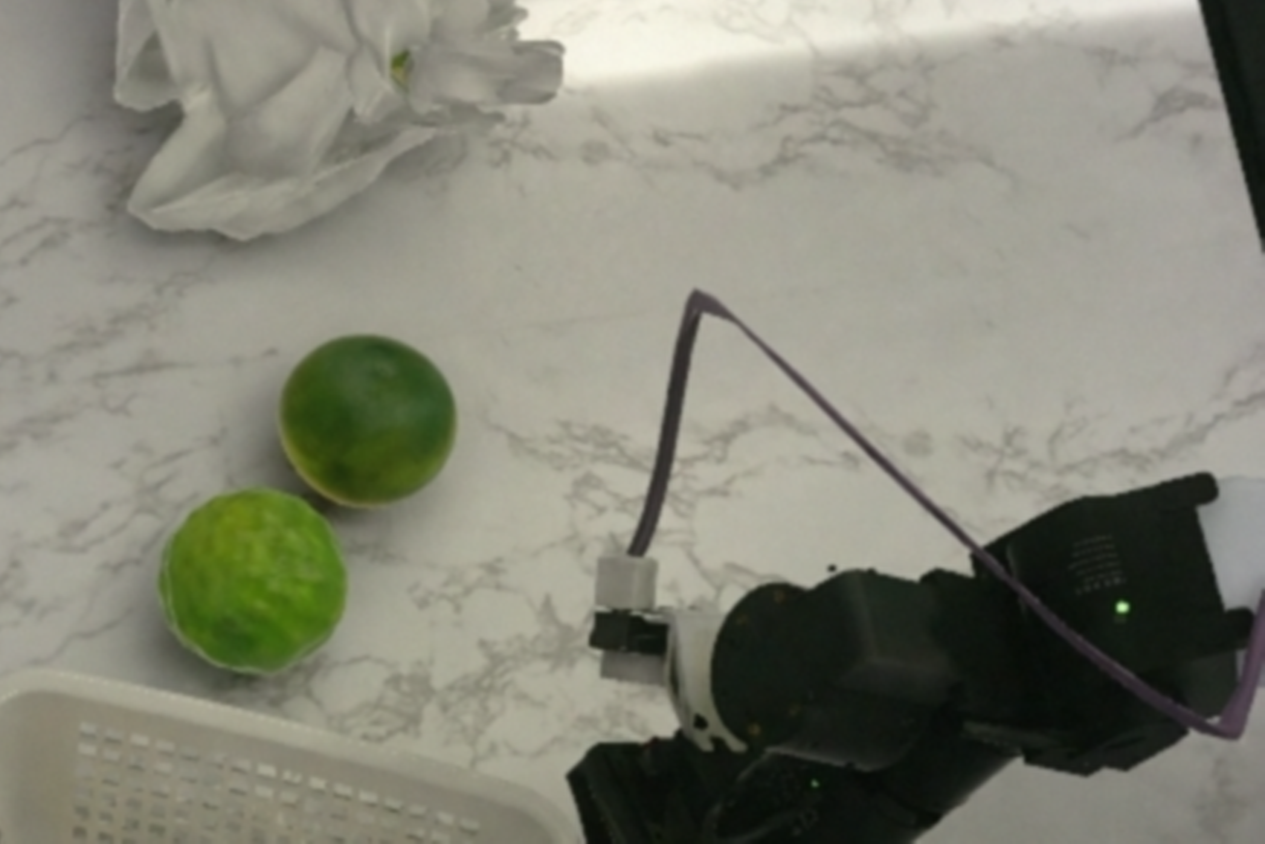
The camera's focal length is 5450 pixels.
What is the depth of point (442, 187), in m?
2.370
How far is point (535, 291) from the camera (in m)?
2.348
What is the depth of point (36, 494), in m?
2.288
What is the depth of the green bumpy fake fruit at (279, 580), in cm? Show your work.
Real span: about 7.8 cm
Edge pixels: (156, 580), (347, 580)
Span in the image = 347 - 156 = 191 px
Distance = focal length * real span / span in the image = 5450 * 7.8 / 191 = 222.6 cm
